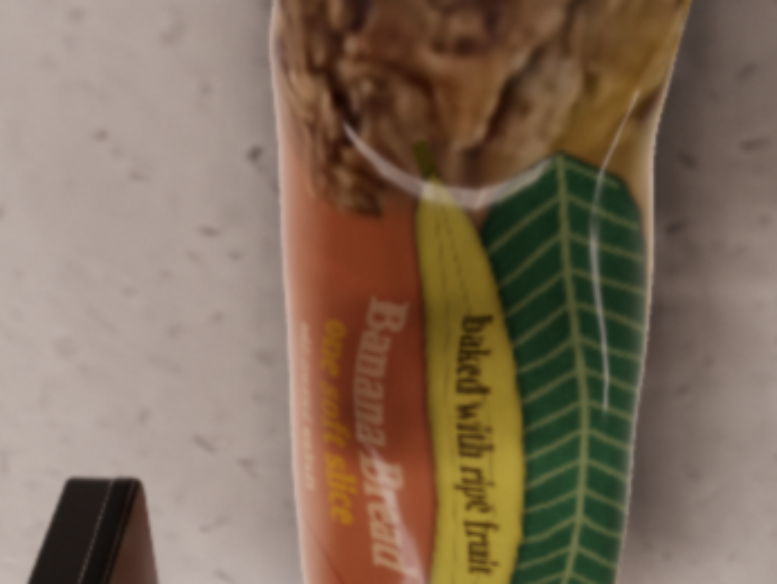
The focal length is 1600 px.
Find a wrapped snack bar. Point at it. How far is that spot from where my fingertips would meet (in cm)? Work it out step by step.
Where the fingertips would meet: at (477, 518), depth ≈ 16.5 cm
Wrapped snack bar: at (510, 210), depth ≈ 16.2 cm
Forward = object depth − fingertip depth = 16.2 − 16.5 = -0.3 cm
Right of the fingertips ≈ 0.3 cm
Down from the fingertips ≈ -3.1 cm
Total distance = √(forward² + right² + down²) = √((-0.3)² + 0.3² + (-3.1)²) = 3.1 cm
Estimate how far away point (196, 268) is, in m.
0.197
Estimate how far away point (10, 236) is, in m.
0.195
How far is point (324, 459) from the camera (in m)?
0.185
